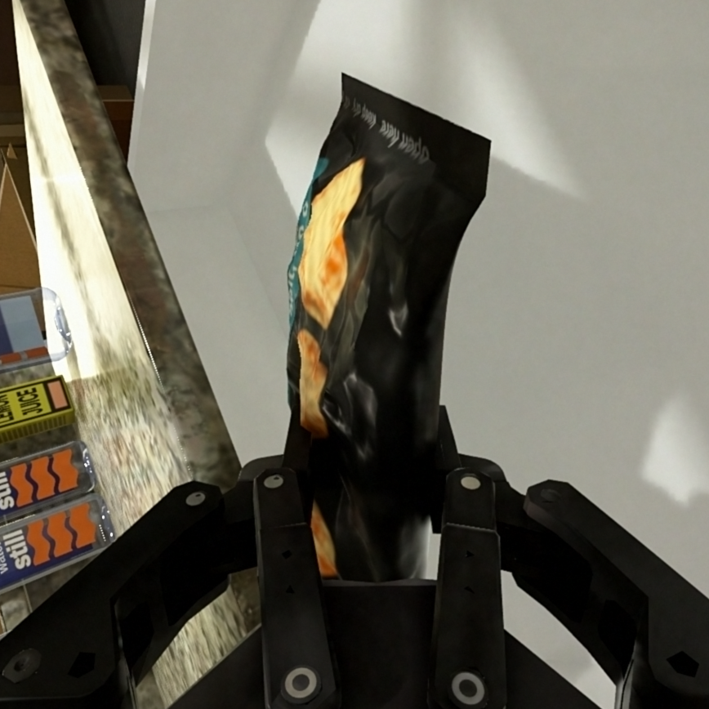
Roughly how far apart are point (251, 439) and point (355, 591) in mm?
285

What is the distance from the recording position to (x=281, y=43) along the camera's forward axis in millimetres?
330

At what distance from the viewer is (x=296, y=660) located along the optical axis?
0.09 metres

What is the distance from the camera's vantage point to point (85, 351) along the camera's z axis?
427 mm

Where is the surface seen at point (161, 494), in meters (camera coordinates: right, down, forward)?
(-0.111, 0.080, 0.314)

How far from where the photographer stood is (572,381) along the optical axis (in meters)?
0.22

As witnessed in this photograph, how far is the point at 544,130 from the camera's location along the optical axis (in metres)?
0.20

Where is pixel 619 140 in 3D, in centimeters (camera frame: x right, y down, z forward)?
(9.0, -7.2, 18.3)

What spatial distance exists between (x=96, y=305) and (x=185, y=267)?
97 millimetres

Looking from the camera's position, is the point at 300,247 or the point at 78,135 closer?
the point at 300,247

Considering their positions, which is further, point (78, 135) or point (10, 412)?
point (10, 412)

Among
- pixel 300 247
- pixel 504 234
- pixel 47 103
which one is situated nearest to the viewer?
pixel 300 247

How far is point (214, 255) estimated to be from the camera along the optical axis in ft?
1.42

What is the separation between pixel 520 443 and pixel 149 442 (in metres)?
0.20

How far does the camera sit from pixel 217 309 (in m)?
0.42

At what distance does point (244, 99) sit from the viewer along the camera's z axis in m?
0.36

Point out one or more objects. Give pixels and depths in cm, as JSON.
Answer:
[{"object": "juice carton", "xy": [55, 410], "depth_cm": 60.8}]

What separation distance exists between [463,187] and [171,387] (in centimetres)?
18.5
